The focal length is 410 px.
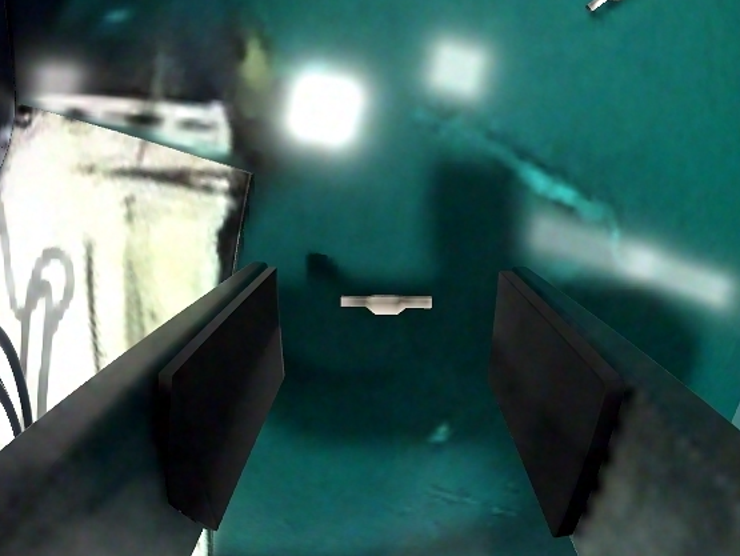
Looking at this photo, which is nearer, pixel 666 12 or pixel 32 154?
pixel 666 12

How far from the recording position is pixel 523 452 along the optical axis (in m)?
0.07

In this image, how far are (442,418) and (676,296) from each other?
0.10 meters

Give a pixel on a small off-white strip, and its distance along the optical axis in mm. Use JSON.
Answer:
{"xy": [371, 302], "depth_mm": 130}

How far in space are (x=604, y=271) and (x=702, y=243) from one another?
4.7cm

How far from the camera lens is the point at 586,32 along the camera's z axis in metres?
0.10

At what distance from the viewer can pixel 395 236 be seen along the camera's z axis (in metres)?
0.13

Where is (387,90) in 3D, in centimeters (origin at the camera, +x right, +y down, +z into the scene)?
(0.5, -5.6, 11.4)

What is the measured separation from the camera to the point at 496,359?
0.295 feet

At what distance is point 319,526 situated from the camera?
165 mm

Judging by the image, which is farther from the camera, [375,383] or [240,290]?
[375,383]

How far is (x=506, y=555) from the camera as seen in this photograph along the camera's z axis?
0.554 ft

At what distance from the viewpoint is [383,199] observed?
0.12 metres

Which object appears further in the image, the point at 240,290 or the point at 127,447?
the point at 240,290

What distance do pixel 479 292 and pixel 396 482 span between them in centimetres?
8.6

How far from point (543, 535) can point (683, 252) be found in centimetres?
14.6

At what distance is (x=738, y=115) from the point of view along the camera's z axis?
0.348 ft

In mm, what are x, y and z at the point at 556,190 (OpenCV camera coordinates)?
(59, -28, 120)
